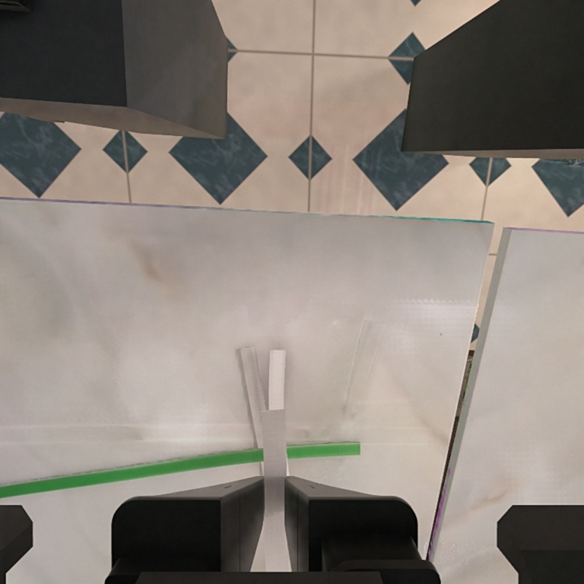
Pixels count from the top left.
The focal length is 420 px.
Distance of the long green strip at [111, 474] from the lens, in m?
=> approximately 0.276 m
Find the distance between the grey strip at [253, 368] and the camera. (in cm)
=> approximately 25.6 cm
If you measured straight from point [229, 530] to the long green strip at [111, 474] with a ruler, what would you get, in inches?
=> approximately 7.7 in
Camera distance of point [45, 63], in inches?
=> approximately 8.0 in
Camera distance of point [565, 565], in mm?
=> approximately 85 mm
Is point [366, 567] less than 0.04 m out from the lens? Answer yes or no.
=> no
